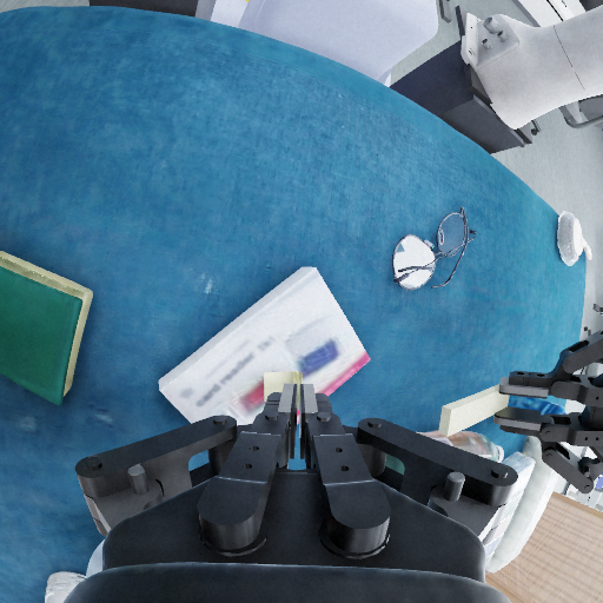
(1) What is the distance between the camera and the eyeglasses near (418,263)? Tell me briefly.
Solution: Approximately 10.9 inches.
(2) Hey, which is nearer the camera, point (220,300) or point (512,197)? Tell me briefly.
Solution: Point (220,300), I think.
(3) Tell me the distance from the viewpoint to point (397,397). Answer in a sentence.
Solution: It's roughly 11.1 inches from the lens.
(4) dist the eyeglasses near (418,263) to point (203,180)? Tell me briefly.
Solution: About 7.8 inches.
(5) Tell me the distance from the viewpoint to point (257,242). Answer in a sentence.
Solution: Point (257,242) sits about 8.6 inches away.
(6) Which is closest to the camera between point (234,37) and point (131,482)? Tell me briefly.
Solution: Point (131,482), it seems.
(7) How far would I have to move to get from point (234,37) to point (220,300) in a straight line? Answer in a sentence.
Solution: It's about 8.8 inches.
